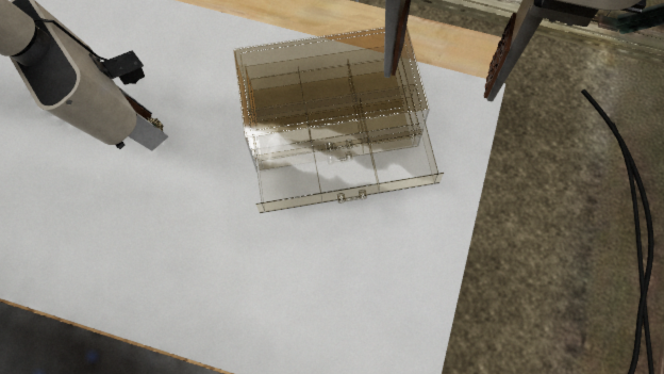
The picture puts the clear brown box at [344, 111] at a depth of 661 mm.
The point at [582, 126] lies at roughly 1416 mm from the camera.
The front-to-back separation from the point at [95, 261] back to the point at [584, 122] is 726 mm.
